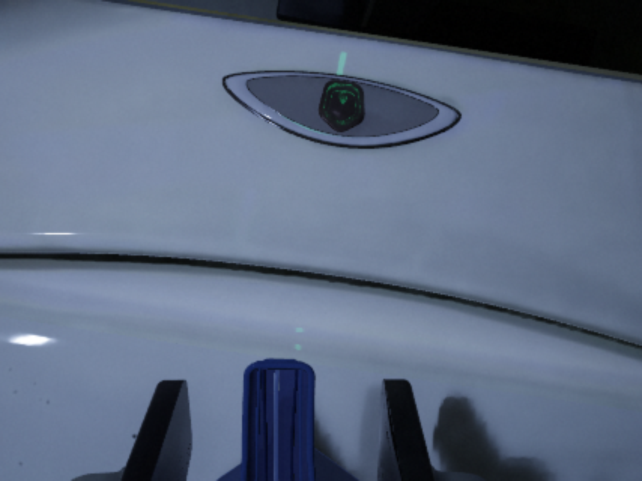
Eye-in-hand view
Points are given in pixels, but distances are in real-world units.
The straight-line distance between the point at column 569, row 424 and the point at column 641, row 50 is 1124 millimeters.
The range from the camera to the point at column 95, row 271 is 211 millimeters.
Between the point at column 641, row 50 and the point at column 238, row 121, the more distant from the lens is the point at column 641, row 50.
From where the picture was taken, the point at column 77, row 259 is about 213 millimeters away.
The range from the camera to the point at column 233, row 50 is 246 millimeters.
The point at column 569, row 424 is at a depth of 201 millimeters.
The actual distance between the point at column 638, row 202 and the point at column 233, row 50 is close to 177 millimeters.
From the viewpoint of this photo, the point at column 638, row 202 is 234 millimeters away.
